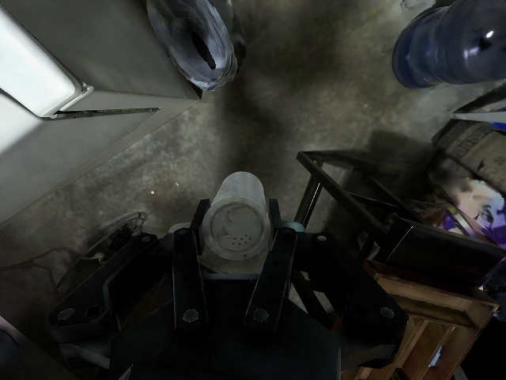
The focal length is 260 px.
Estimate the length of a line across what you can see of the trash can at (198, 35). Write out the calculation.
Real size ≈ 19.3 cm
Edges: (165, 53), (224, 23)
Size in the image = √((224 − 165)² + (53 − 23)²) = 66 px
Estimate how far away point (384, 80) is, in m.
1.066
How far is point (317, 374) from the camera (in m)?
0.081
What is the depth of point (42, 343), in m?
1.394
